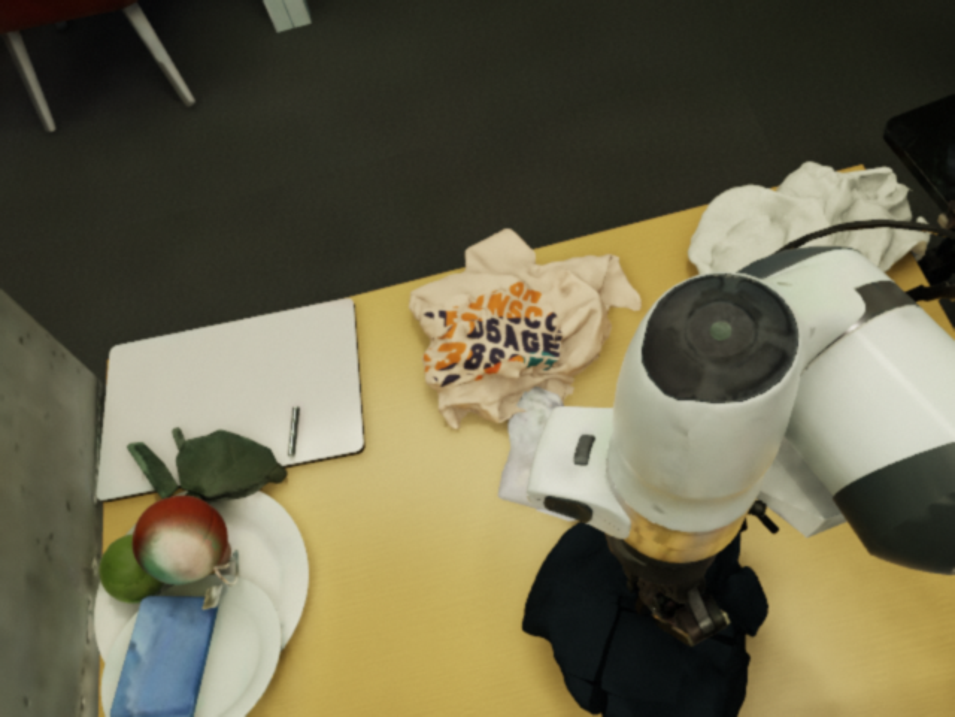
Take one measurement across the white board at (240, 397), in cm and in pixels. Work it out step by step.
Physical span ≈ 29.8 cm
Edges: (103, 424), (359, 375)
Span in pixels = √((359 − 103)² + (424 − 375)²) = 261 px
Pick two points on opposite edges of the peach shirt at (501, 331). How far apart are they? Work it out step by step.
Physical span ≈ 25.1 cm
Edges: (423, 371), (623, 271)
Span in pixels = √((623 − 423)² + (371 − 271)²) = 224 px
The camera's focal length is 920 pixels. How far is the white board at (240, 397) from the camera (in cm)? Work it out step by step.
Depth = focal length × physical span ÷ span in pixels = 920 × 29.8 ÷ 261 = 105.0 cm
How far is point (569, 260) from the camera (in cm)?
102.7
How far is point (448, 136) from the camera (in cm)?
218.4
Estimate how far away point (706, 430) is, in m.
0.421
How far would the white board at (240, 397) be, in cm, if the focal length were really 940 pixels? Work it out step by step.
Depth = focal length × physical span ÷ span in pixels = 940 × 29.8 ÷ 261 = 107.3 cm
